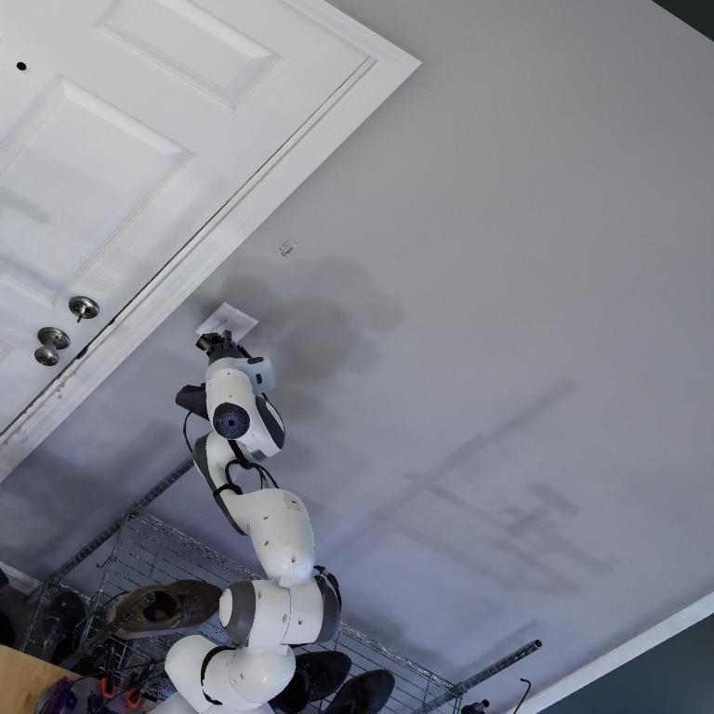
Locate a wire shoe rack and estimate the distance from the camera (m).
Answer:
(71, 563), 5.120 m

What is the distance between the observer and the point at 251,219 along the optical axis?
4.104 metres

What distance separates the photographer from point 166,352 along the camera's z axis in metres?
4.490

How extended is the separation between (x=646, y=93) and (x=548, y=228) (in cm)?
39.2

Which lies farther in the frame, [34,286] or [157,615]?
[157,615]

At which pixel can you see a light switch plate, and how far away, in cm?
[210,327], 438.7 cm

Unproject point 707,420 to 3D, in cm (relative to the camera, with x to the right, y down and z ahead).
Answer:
(68.6, 12.5, 431.1)

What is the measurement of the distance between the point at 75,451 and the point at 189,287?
0.699m

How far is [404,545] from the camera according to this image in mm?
4857

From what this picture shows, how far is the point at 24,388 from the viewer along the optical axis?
184.92 inches

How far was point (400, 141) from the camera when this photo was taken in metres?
3.884

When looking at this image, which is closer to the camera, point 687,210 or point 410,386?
point 687,210

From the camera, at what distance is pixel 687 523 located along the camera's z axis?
4581 mm

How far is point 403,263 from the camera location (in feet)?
13.571

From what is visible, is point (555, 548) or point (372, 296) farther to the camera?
point (555, 548)

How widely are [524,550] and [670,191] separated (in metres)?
1.185

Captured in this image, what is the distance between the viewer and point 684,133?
3732mm

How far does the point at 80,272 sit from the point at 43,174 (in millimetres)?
281

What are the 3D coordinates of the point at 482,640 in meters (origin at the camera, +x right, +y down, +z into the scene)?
(0.291, 0.654, 5.086)
